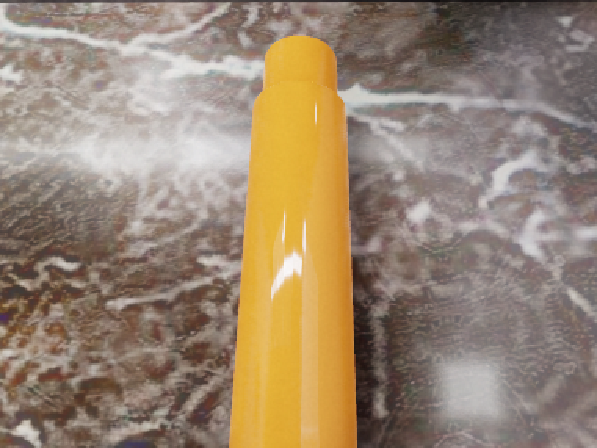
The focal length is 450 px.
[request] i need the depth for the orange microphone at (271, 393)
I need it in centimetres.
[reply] It's about 10.6 cm away.
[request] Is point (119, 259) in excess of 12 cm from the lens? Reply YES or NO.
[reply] YES
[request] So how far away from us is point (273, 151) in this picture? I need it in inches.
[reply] Roughly 5.2 in from the viewpoint.
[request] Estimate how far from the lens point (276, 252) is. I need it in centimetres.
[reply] 11.9 cm, roughly.
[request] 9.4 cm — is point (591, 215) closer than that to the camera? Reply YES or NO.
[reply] NO
